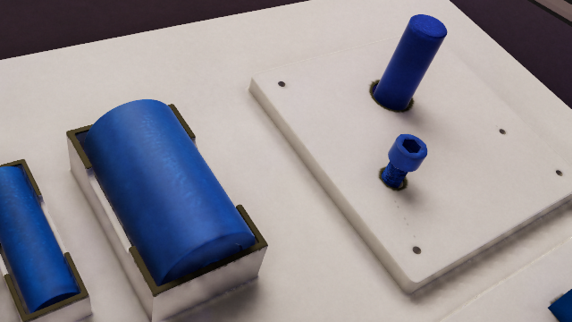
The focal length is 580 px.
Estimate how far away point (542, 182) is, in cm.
24.6
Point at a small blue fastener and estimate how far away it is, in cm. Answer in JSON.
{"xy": [405, 154], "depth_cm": 20.9}
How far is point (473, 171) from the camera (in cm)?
24.0
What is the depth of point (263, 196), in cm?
21.7
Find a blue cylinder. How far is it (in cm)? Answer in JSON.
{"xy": [394, 93], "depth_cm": 24.7}
